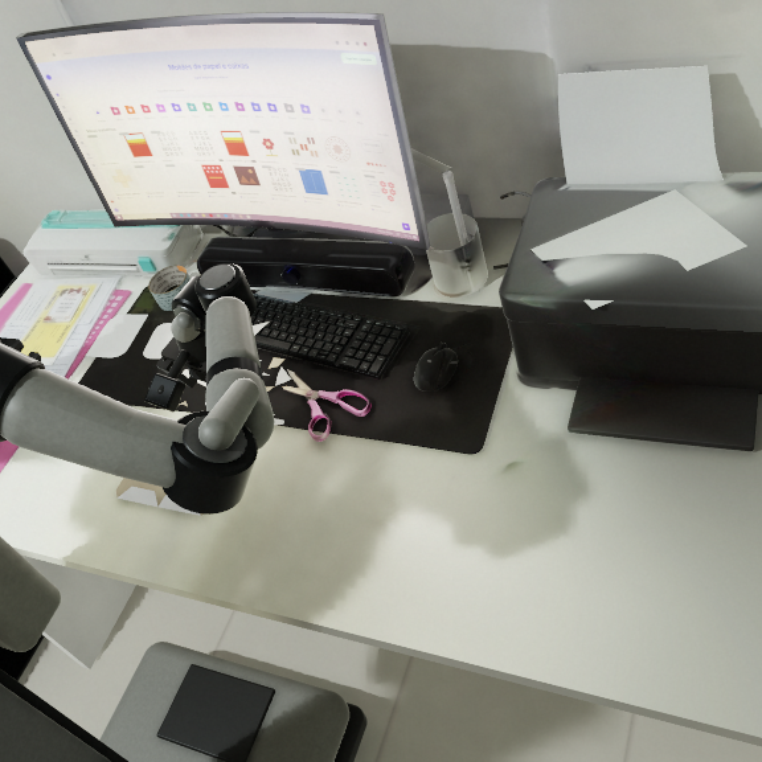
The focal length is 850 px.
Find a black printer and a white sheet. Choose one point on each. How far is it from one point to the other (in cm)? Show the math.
Black printer: pixel (651, 375), depth ≈ 113.9 cm
White sheet: pixel (621, 125), depth ≈ 118.4 cm
Difference in the image plane ≈ 34.7 cm
Depth difference = 118.4 − 113.9 = 4.5 cm
Distance = √(difference in the image plane² + depth difference²) = √(34.7² + 4.5²) = 35.0 cm
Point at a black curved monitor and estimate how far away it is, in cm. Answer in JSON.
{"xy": [296, 139], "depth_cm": 126.9}
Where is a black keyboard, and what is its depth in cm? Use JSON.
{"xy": [348, 352], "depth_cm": 134.8}
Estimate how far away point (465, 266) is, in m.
1.336
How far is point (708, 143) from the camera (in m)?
1.145
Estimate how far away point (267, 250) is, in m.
1.511
